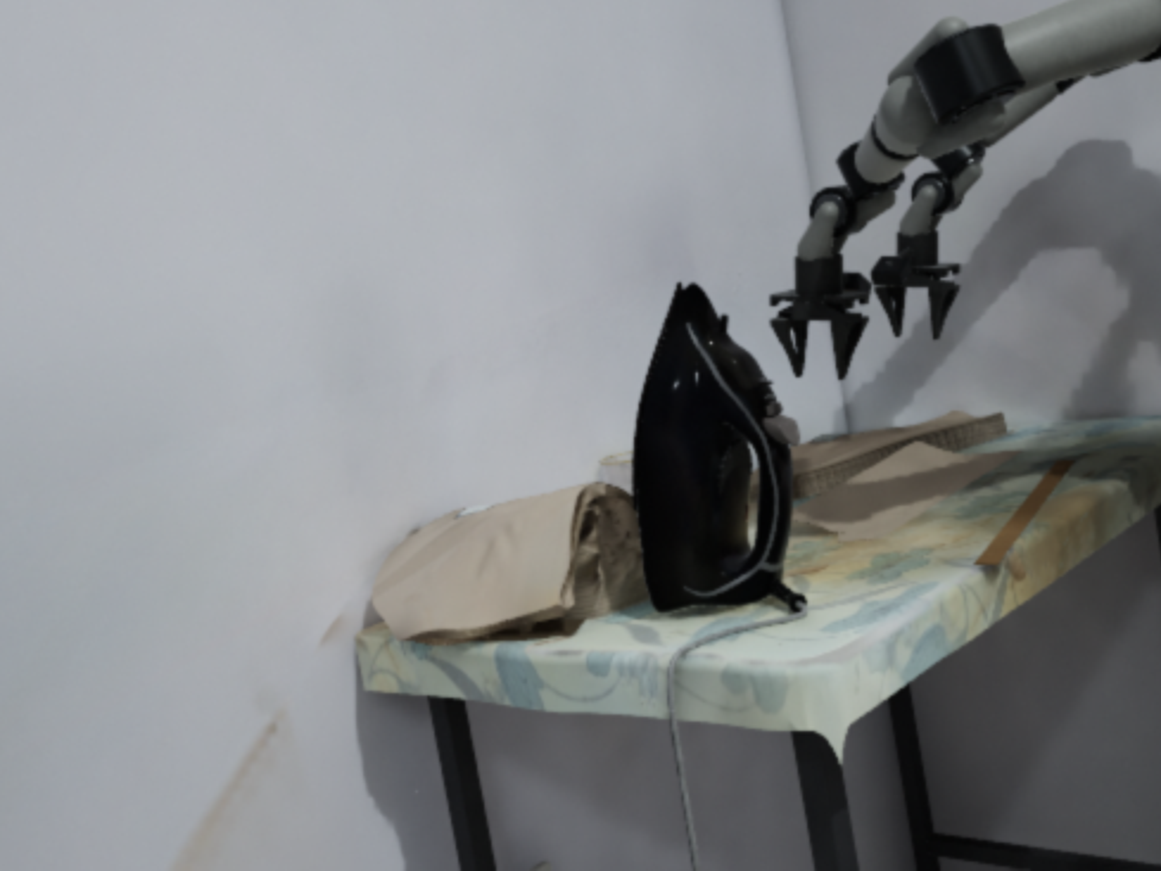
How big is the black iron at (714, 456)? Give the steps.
Actual size ~ 29.3 cm
Endpoints: (708, 299), (721, 604)
Size in the image = sqrt((721 - 708)**2 + (604 - 299)**2) = 305 px
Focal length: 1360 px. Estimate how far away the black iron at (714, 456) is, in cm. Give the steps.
Depth = focal length * actual size / size in the image = 1360 * 29.3 / 305 = 130.6 cm
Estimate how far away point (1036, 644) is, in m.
2.171
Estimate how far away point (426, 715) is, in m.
1.572
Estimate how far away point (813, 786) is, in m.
1.202
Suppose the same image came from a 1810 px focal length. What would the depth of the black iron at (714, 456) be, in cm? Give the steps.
Depth = focal length * actual size / size in the image = 1810 * 29.3 / 305 = 173.9 cm
